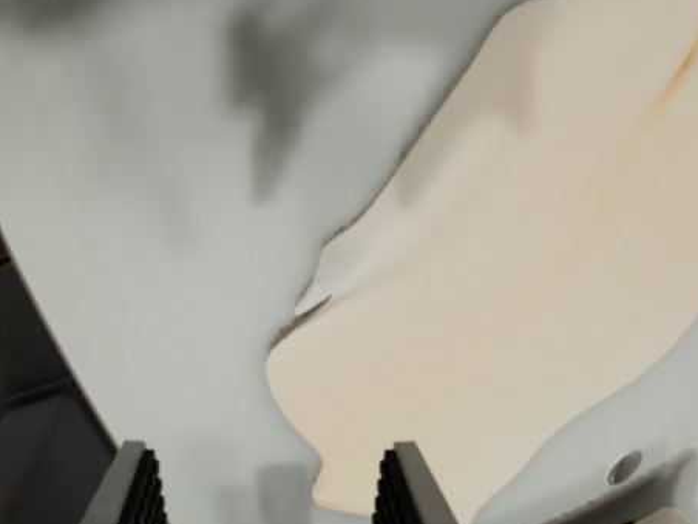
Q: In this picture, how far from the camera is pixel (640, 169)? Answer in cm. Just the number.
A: 21.0
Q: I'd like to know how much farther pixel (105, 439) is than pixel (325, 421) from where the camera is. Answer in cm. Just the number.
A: 45.9
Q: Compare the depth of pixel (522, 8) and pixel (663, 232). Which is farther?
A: pixel (663, 232)
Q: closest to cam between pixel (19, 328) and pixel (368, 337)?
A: pixel (368, 337)
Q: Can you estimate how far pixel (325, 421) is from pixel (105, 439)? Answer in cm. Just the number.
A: 61.6
